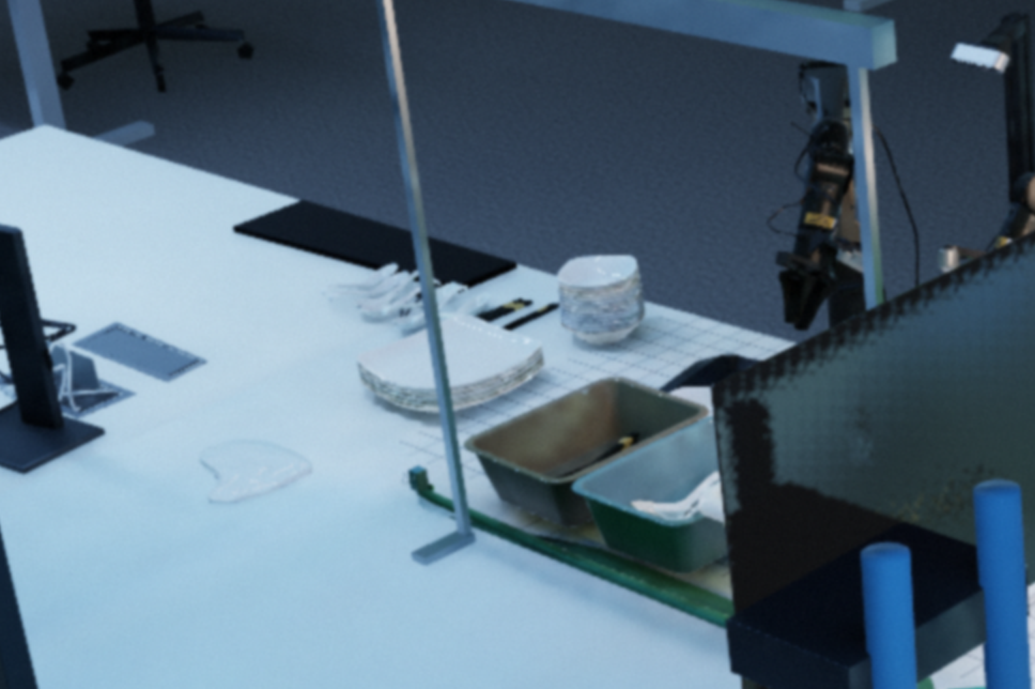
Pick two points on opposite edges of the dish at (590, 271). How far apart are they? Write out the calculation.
True size ≈ 12.3 cm
Edges: (558, 273), (634, 273)
Apparent size = 634 − 558 = 76 px
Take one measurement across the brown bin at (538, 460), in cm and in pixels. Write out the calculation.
True size ≈ 31.5 cm
Edges: (496, 493), (697, 403)
Apparent size = √((697 − 496)² + (493 − 403)²) = 220 px
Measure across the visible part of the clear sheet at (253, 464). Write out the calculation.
True size ≈ 13.2 cm
Edges: (214, 476), (300, 452)
Apparent size = √((300 − 214)² + (476 − 452)²) = 89 px
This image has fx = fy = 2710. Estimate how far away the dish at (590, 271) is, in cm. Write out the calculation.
Distance from the camera = focal length × true size ÷ apparent size = 2710 × 12.3 ÷ 76 = 438.6 cm
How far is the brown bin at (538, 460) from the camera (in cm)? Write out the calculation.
Distance from the camera = focal length × true size ÷ apparent size = 2710 × 31.5 ÷ 220 = 388.0 cm
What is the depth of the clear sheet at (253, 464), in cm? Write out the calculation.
Distance from the camera = focal length × true size ÷ apparent size = 2710 × 13.2 ÷ 89 = 401.9 cm
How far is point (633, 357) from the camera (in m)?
4.29
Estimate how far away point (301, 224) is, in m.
4.99
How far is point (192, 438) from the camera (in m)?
4.18
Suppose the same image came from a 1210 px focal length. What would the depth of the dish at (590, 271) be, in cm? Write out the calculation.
Distance from the camera = focal length × true size ÷ apparent size = 1210 × 12.3 ÷ 76 = 195.8 cm
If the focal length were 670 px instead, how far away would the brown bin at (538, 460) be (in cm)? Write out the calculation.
Distance from the camera = focal length × true size ÷ apparent size = 670 × 31.5 ÷ 220 = 95.9 cm
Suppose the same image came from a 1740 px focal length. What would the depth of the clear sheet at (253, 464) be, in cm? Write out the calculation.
Distance from the camera = focal length × true size ÷ apparent size = 1740 × 13.2 ÷ 89 = 258.1 cm
